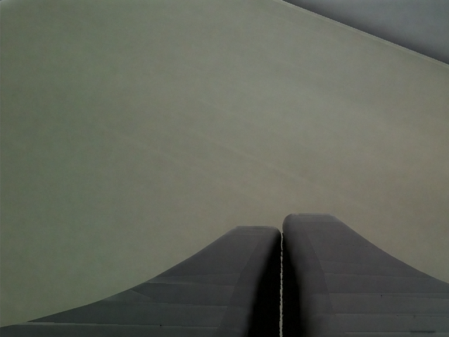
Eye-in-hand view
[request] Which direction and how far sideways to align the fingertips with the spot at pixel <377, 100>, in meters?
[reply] right 0.029 m
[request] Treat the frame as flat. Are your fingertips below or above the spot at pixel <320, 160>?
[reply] below
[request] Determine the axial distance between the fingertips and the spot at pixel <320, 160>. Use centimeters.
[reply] 10.8 cm
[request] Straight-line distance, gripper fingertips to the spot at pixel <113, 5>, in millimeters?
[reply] 182 mm
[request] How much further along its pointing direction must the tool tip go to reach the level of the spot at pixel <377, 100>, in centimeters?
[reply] 14.3 cm
